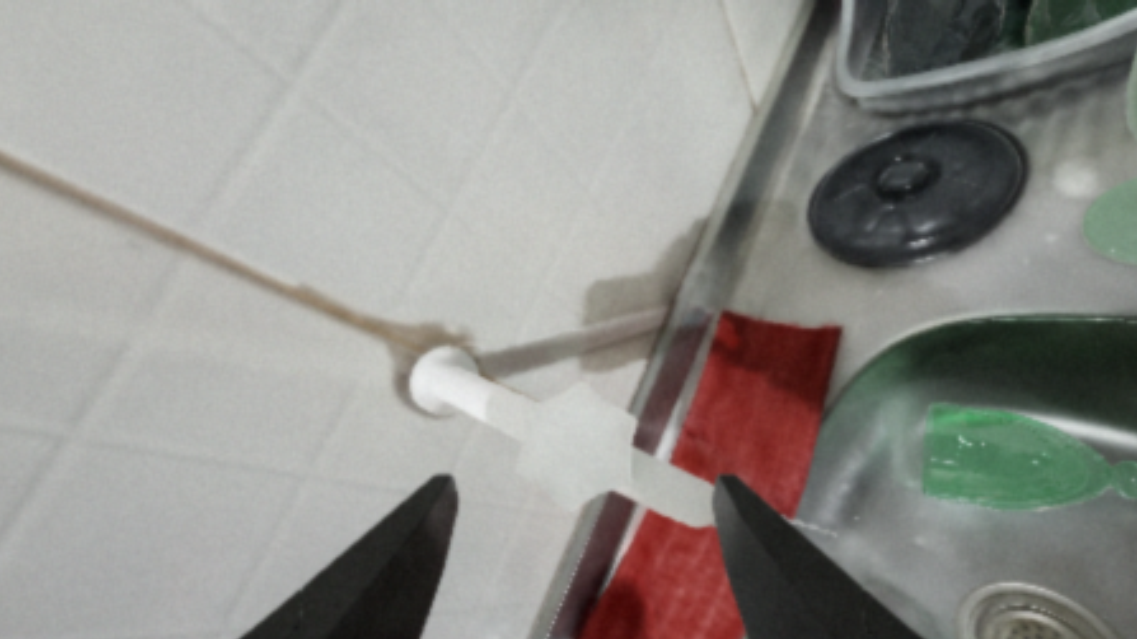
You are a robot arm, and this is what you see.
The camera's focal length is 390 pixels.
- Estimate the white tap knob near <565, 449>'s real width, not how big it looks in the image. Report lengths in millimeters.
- 30 millimeters.
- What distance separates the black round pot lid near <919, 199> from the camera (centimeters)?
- 30.7 centimeters.
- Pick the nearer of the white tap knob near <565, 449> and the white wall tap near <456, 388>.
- The white tap knob.
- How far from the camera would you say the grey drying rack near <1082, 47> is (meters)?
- 0.266 meters.
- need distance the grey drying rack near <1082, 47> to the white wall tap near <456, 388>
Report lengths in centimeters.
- 46.3 centimeters.
